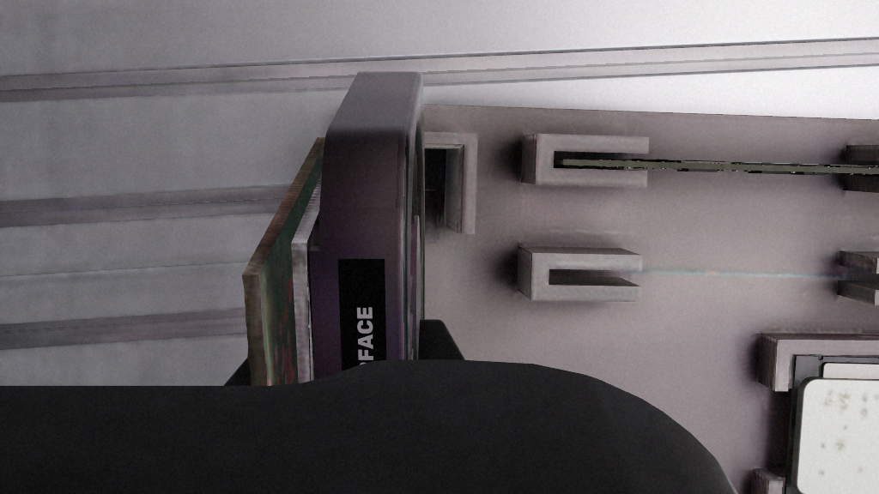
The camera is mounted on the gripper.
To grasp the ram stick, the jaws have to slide right.
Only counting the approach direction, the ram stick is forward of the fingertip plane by 15 centimeters.
